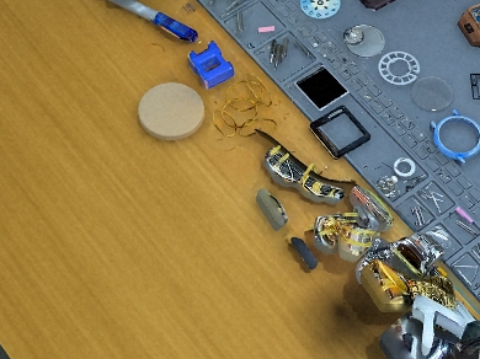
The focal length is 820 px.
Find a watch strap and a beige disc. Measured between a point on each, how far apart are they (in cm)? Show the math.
Watch strap: at (278, 164), depth ≈ 66.6 cm
Beige disc: at (170, 105), depth ≈ 69.6 cm
Offset across the image ≈ 10.8 cm
Depth offset = 69.6 - 66.6 = 3.0 cm
Total distance = √(offset across the image² + depth offset²) = √(10.8² + 3.0²) = 11.2 cm
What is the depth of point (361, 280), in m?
0.599
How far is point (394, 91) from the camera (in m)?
0.715
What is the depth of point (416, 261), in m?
0.610
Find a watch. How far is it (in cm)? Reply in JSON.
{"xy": [422, 332], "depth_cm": 59.1}
